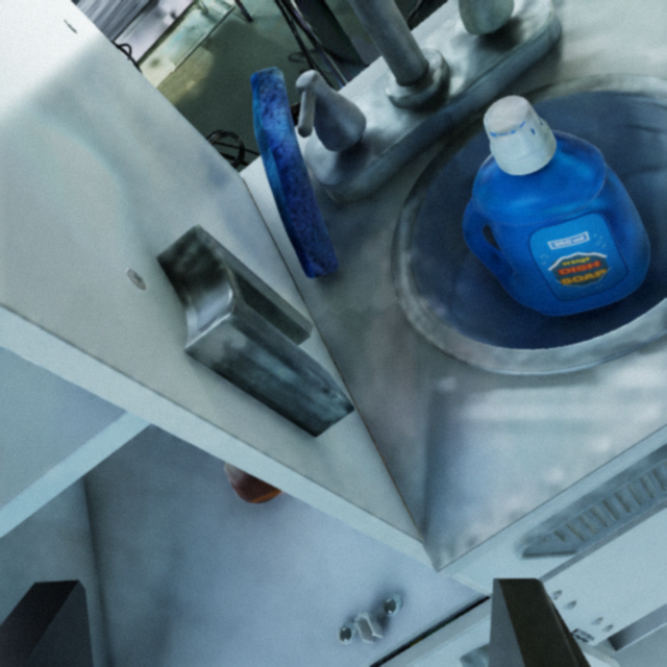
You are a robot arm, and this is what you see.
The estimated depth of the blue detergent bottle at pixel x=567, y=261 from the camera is 32.3 centimeters.
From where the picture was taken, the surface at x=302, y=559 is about 41.1 centimeters away.
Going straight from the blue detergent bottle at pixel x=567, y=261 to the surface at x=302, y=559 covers 22.7 centimeters.
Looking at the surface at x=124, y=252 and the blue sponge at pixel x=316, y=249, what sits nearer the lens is the surface at x=124, y=252.
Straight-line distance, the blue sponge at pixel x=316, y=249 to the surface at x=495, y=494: 15.2 centimeters.
